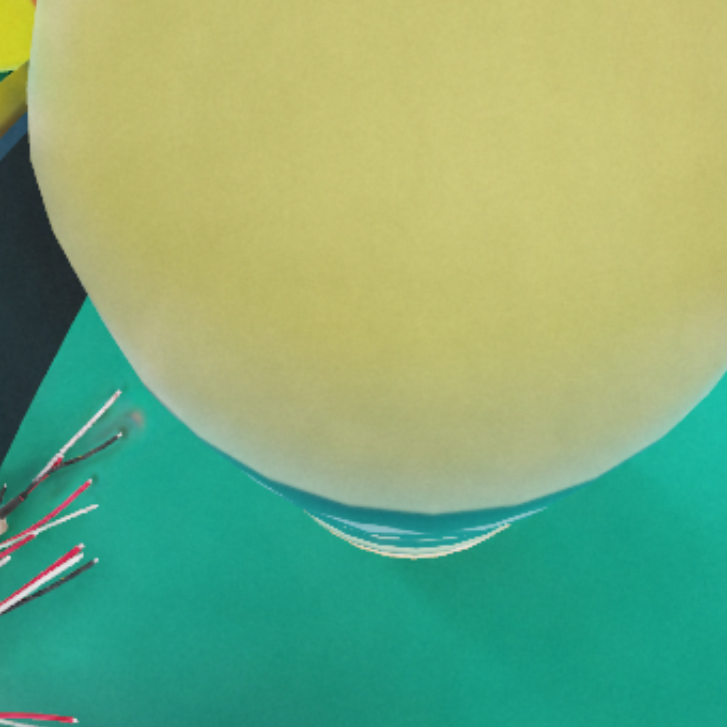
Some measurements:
Q: Under 2 centimeters from the camera, pixel [462, 206]? (Y/N)
A: N
Q: I need to know: is pixel [542, 105] over 2 centimeters from the camera? (Y/N)
A: Y
Q: How far does pixel [462, 206] sit from pixel [302, 169] in cm?
A: 0.7 centimeters
Q: From where this photo was taken, how far away is pixel [501, 125] in cm?
A: 3.3 centimeters
